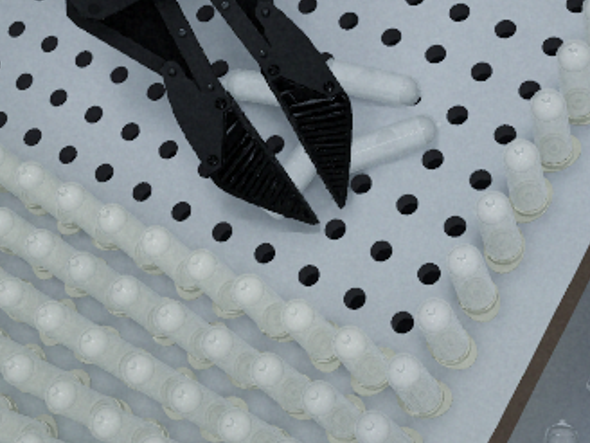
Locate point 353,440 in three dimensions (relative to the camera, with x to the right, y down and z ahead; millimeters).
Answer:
(24, 91, 458)

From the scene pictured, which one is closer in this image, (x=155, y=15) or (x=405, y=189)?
(x=155, y=15)

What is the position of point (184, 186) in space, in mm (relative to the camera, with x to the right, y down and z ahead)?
(-53, -17, 528)

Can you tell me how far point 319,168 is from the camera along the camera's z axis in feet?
1.552

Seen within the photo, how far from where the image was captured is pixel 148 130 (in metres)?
0.545

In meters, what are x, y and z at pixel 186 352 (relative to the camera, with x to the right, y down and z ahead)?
(-0.049, 0.059, 0.496)

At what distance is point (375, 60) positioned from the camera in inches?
20.63

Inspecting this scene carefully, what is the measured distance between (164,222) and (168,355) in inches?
2.58

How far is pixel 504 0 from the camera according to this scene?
1.693 ft

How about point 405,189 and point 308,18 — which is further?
point 308,18

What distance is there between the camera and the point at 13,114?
1.878 ft

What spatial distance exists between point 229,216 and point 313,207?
0.041 meters

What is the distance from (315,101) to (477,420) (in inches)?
5.83

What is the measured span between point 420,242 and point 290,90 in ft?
0.293

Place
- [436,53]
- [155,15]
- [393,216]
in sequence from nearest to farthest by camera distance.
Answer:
[155,15]
[393,216]
[436,53]

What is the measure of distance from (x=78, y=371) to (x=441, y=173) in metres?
0.189

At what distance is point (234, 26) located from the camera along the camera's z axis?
0.446 meters

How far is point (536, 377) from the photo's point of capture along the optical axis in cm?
48.8

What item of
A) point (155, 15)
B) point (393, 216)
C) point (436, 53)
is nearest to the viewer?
point (155, 15)

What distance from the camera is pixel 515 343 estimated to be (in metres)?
0.456

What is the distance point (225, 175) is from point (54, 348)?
0.125 m

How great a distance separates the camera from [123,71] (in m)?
0.569
